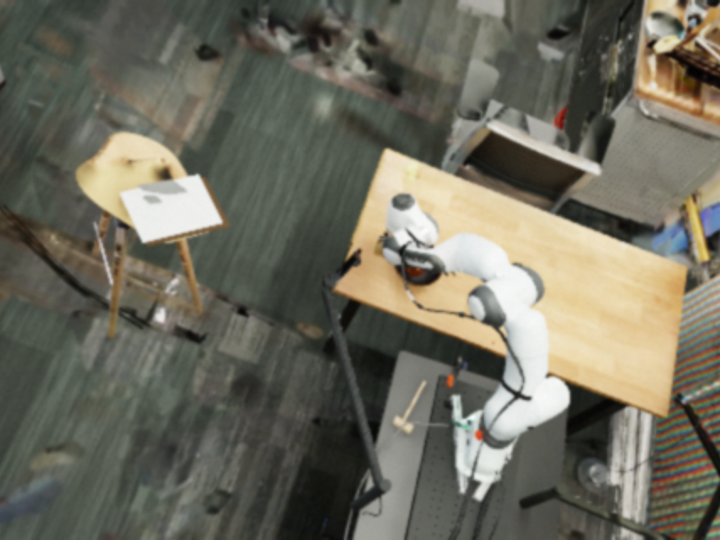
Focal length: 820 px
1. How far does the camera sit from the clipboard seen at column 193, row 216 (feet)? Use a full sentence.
The clipboard seen at column 193, row 216 is at a depth of 8.6 ft.
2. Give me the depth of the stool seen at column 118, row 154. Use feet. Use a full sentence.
From the viewpoint of this photo, the stool seen at column 118, row 154 is 8.8 ft away.
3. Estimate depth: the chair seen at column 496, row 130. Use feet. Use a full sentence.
The photo places the chair seen at column 496, row 130 at a depth of 8.9 ft.
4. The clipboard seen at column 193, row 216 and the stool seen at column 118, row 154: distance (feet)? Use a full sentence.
The distance separating the clipboard seen at column 193, row 216 and the stool seen at column 118, row 154 is roughly 1.1 ft.
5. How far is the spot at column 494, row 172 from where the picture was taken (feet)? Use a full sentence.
The z-distance from the camera to the spot at column 494, row 172 is 10.1 ft.
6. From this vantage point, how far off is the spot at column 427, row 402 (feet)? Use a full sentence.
The spot at column 427, row 402 has a depth from the camera of 8.6 ft.
